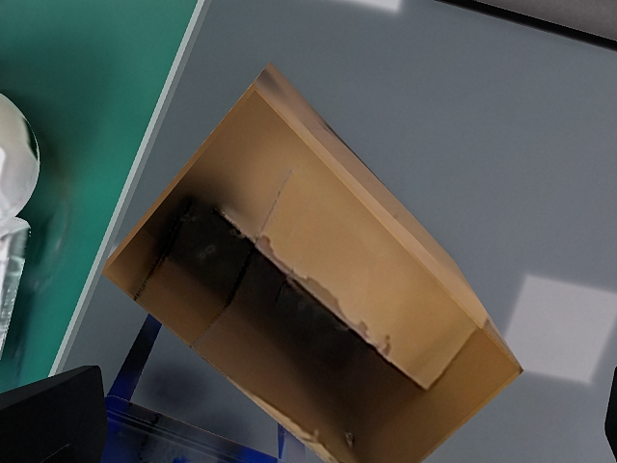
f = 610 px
Q: From where the camera stands, is the spot at pixel (x=277, y=360) or the spot at pixel (x=127, y=280) closer? Reply in plain English.
A: When the spot at pixel (x=277, y=360) and the spot at pixel (x=127, y=280) are compared by distance to the camera, the closer is the spot at pixel (x=127, y=280).
Q: How far would I have to move to get from the cardboard box near (x=336, y=356) to the spot at pixel (x=77, y=432) in a straight line? (in inches) Reply in plain English.
A: The distance of the cardboard box near (x=336, y=356) from the spot at pixel (x=77, y=432) is about 33.6 inches.
Q: Who is nearer to the camera, the cardboard box near (x=336, y=356) or the spot at pixel (x=77, y=432)? Reply in plain English.
A: The nearer to the camera, of the cardboard box near (x=336, y=356) and the spot at pixel (x=77, y=432), is the spot at pixel (x=77, y=432).
